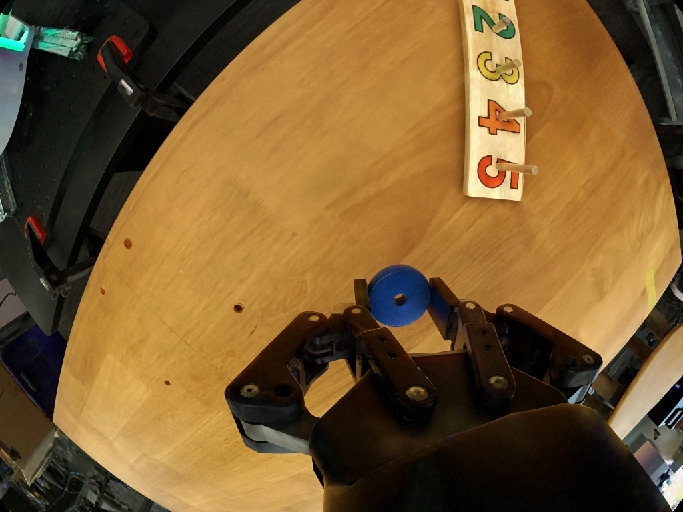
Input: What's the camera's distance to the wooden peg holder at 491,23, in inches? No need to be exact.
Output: 6 inches
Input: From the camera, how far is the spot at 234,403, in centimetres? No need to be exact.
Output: 7 centimetres
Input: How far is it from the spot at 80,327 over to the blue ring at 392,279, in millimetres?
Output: 393 millimetres
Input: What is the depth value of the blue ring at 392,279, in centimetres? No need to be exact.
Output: 16 centimetres
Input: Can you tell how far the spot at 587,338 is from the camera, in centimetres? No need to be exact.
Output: 27 centimetres
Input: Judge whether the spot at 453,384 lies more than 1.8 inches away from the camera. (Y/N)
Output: Y
